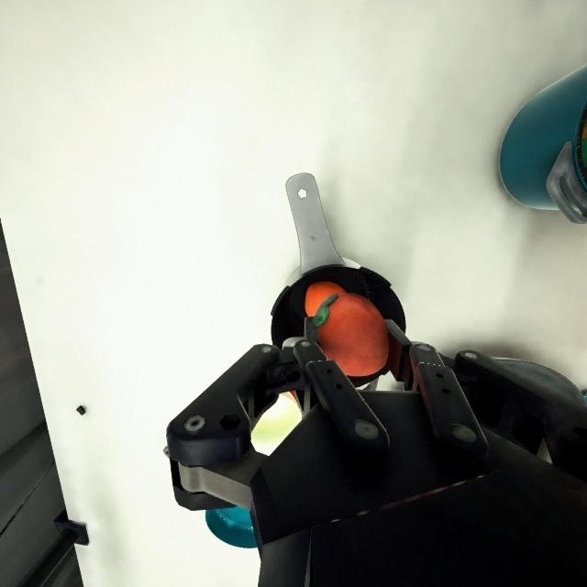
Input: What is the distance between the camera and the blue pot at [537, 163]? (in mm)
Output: 202mm.
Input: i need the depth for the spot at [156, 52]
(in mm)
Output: 229mm.
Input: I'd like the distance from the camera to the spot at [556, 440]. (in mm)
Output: 75mm.
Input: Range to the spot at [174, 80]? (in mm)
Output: 235mm.
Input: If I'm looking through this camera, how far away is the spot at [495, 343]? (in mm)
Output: 303mm.
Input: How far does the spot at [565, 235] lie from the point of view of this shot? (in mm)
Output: 266mm.
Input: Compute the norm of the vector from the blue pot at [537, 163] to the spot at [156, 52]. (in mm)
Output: 336mm.
